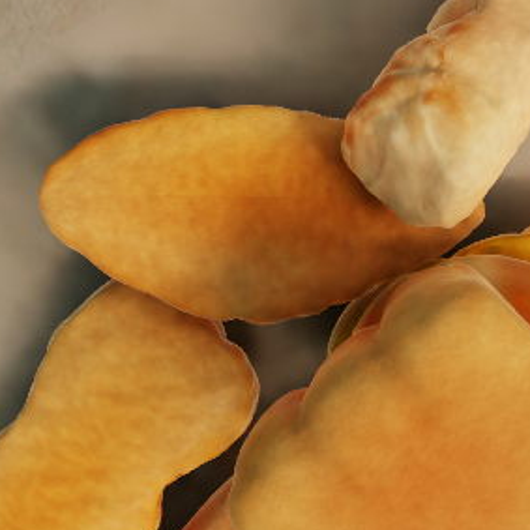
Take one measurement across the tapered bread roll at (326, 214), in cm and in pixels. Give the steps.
Real size ≈ 14.1 cm
Opposite edges: (41, 214), (484, 214)
Size in pixels = 484 − 41 = 443 px
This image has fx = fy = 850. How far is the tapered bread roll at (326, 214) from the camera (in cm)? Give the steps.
Depth = focal length × real size / size in pixels = 850 × 14.1 / 443 = 27.1 cm
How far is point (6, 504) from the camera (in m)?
0.285
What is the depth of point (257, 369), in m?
0.316
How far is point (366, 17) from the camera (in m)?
0.292
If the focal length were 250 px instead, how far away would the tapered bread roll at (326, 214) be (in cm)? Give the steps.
Depth = focal length × real size / size in pixels = 250 × 14.1 / 443 = 8.0 cm
